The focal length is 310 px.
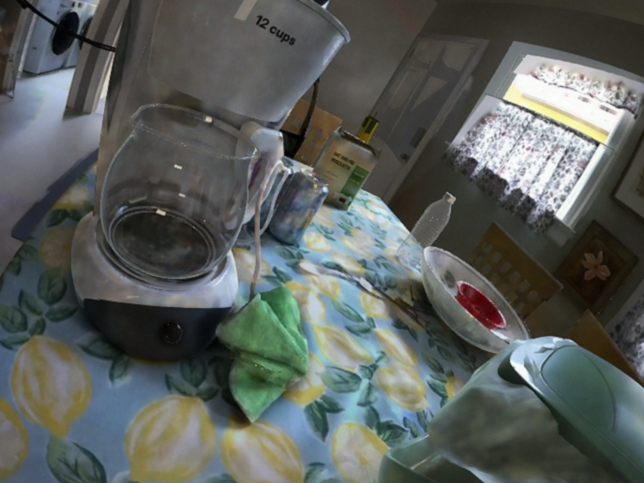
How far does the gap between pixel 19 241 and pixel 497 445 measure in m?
1.628

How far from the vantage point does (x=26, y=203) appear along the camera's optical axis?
42.68 inches

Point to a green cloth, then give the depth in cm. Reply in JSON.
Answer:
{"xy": [248, 332], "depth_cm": 27.1}

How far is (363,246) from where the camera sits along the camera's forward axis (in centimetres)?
71.0

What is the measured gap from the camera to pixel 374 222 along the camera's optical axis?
0.912 metres

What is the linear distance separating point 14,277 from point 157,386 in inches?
7.28

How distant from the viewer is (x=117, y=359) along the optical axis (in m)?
0.219

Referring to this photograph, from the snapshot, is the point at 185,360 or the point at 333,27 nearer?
the point at 333,27

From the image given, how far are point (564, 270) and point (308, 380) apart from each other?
1.434 meters

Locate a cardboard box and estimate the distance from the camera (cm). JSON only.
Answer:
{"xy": [345, 182], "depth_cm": 81.9}

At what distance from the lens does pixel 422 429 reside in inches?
12.74

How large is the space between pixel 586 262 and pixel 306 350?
4.753 feet

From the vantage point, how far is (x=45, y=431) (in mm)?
131

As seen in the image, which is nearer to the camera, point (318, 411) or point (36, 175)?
point (318, 411)

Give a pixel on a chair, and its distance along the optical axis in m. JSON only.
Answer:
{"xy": [511, 248], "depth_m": 1.119}

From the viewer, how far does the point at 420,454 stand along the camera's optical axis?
193 mm

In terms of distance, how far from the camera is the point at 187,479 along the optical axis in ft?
0.557

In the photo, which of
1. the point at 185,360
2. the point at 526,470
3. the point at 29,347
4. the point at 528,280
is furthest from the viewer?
the point at 528,280

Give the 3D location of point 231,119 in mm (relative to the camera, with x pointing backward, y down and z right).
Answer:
(-314, -133, -99)

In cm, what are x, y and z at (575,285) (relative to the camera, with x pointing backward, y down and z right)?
(-110.2, 20.4, 116.3)
